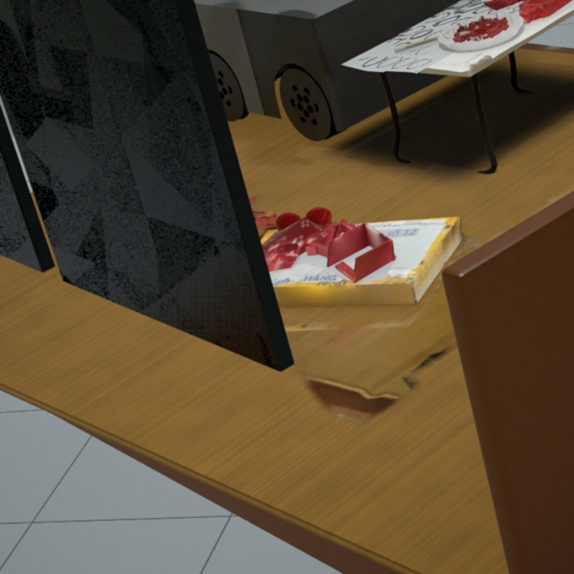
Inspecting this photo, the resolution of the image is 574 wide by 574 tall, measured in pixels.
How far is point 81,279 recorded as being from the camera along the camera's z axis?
197.4 cm

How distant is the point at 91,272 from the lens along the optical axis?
78.49 inches

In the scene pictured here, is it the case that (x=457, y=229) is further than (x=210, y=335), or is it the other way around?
(x=457, y=229)

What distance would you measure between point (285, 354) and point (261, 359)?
3.2cm

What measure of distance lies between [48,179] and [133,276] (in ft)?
0.552

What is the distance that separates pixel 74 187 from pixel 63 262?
0.153 m

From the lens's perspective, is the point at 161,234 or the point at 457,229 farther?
the point at 457,229

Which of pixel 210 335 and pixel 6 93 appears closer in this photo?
pixel 210 335

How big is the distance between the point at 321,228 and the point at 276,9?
0.707 metres

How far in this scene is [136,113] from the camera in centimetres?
171.4

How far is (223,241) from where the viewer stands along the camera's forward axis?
66.61 inches

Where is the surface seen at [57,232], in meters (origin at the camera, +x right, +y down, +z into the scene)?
(-0.274, -0.065, 1.968)

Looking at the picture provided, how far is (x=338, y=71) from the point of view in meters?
3.621

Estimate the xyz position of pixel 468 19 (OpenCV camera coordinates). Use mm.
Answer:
(385, -567, 3480)

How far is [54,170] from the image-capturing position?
1894 millimetres

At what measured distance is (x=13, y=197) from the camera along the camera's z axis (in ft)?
6.832

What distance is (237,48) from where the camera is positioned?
384.4 centimetres
